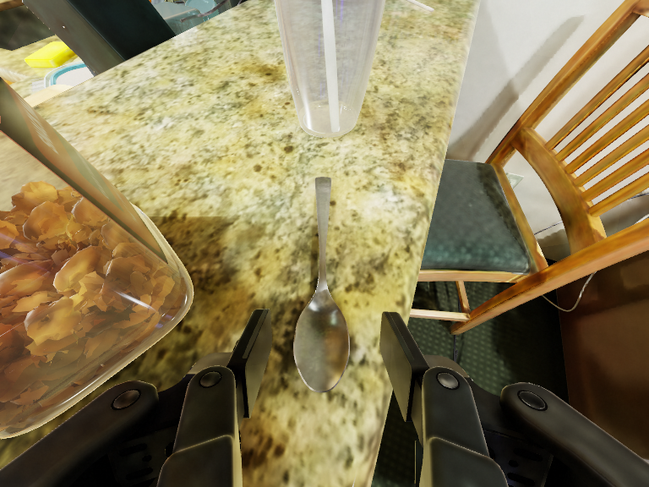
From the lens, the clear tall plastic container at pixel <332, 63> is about 19 centimeters away.
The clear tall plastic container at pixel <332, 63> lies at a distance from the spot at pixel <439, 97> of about 19 centimeters.
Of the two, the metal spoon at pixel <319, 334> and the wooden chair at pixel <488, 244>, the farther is the wooden chair.
